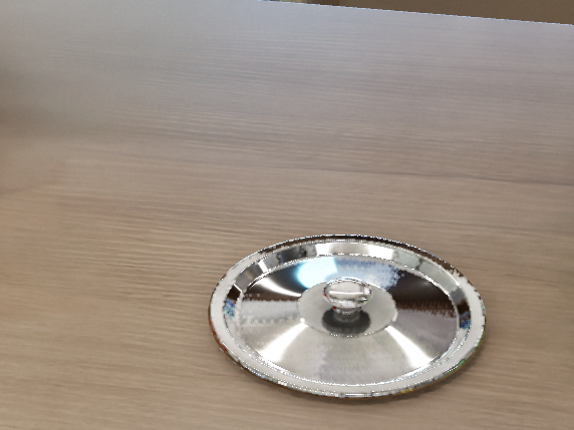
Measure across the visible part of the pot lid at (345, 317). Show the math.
Real size ≈ 9.8 cm
Edge pixels: (207, 317), (485, 317)
Apparent size = 485 − 207 = 278 px
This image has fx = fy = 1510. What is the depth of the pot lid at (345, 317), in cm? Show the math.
Depth = focal length × real size / apparent size = 1510 × 9.8 / 278 = 53.2 cm
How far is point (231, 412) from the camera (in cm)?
49.8
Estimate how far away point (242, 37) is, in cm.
72.6
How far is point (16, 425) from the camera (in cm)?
49.3
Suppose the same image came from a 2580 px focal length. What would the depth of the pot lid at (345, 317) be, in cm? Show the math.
Depth = focal length × real size / apparent size = 2580 × 9.8 / 278 = 90.9 cm
